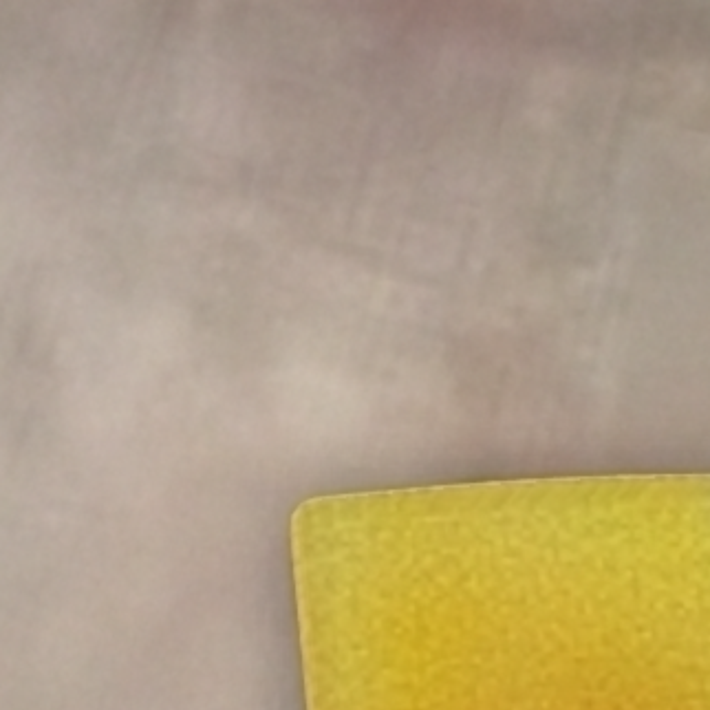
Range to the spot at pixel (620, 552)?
approximately 25.8 centimetres
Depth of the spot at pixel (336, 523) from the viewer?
approximately 26.2 centimetres
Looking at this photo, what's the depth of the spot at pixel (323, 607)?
approximately 25.8 centimetres
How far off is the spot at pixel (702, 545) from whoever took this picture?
approximately 25.7 centimetres
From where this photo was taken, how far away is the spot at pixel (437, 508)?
approximately 26.2 centimetres
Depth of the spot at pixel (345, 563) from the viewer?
approximately 26.0 centimetres
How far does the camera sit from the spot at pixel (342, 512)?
approximately 26.3 centimetres
